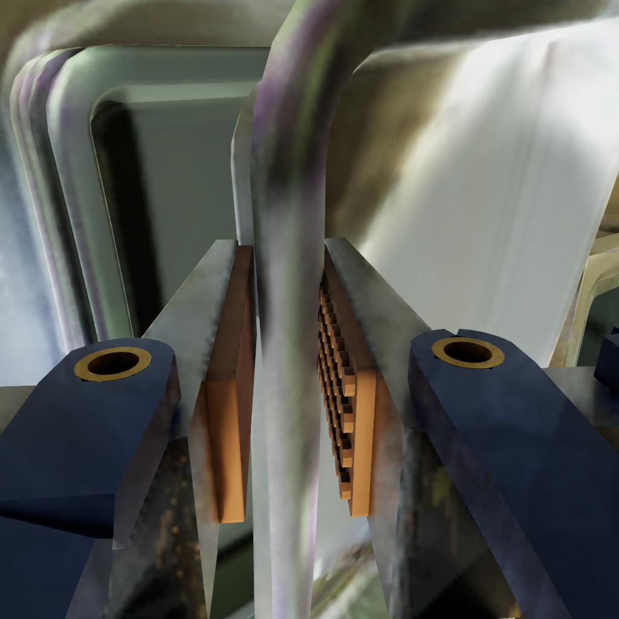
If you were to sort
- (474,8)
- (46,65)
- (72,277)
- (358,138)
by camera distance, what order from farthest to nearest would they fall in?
(72,277) > (46,65) > (358,138) > (474,8)

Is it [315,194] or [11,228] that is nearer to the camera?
[315,194]

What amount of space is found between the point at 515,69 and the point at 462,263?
0.260 ft

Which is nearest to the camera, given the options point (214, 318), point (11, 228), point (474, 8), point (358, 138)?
point (214, 318)

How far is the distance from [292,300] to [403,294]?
0.120m

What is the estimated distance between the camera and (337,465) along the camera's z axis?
2.46 inches

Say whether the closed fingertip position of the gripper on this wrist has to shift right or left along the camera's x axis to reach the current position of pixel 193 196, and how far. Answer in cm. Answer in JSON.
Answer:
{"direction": "left", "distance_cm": 5.0}

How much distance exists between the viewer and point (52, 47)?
0.232 meters

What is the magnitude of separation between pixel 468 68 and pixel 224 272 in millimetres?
128

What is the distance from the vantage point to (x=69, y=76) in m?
0.160

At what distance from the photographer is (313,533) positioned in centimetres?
11.7

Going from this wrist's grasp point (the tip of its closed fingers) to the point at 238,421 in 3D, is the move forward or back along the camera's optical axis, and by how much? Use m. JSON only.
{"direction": "back", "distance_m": 0.049}

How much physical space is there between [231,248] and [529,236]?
0.655 ft

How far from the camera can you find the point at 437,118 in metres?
0.160

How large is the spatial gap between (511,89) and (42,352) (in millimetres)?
260

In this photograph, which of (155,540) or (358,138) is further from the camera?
(358,138)

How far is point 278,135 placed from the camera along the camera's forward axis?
62 mm

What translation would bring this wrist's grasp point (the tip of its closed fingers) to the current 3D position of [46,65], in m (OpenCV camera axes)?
(-0.085, -0.081, 0.069)

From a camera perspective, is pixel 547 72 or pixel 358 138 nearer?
pixel 358 138

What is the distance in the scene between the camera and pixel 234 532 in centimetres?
32.8

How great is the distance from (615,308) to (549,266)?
3.441 feet

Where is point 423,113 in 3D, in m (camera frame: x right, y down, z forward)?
(0.035, -0.060, 0.153)

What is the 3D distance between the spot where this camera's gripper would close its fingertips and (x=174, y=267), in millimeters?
154

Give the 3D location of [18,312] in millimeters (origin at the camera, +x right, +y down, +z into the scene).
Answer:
(-150, 2, 256)

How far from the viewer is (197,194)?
23.9cm

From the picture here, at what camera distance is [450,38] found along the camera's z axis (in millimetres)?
85

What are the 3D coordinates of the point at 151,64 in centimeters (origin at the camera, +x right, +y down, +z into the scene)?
(-5.5, -8.6, 17.4)
